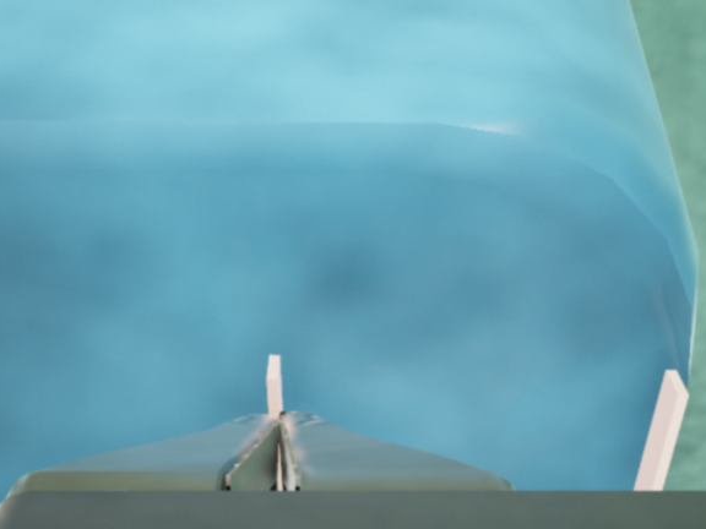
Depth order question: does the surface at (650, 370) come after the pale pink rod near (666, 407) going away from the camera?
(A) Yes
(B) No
(A) Yes
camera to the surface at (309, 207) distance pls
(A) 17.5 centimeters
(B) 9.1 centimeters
(A) 17.5 centimeters
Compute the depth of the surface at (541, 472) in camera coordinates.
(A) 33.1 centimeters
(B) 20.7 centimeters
(B) 20.7 centimeters
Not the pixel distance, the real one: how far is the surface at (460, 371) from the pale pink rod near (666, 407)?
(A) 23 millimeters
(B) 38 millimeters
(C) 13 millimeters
(B) 38 millimeters
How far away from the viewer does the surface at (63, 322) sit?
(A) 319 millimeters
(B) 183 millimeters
(B) 183 millimeters
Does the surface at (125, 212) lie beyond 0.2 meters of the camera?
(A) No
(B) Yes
(A) No
